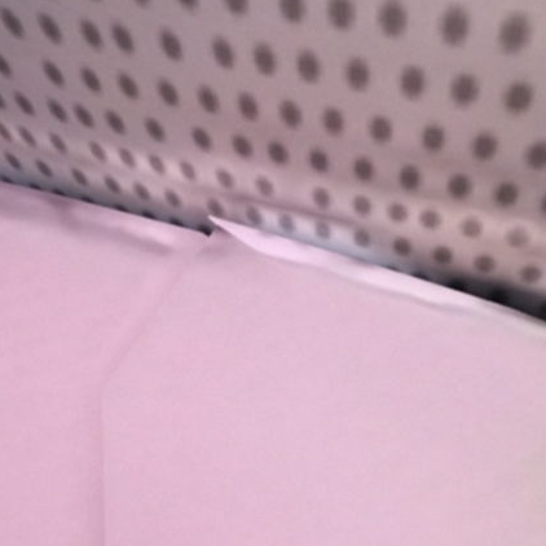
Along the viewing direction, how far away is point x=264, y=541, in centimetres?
I'd say 6.5 cm.
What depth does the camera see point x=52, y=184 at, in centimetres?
Point x=52, y=184 sits about 17.6 cm away.
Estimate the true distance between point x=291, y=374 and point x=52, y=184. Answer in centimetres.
Approximately 11.8 cm.
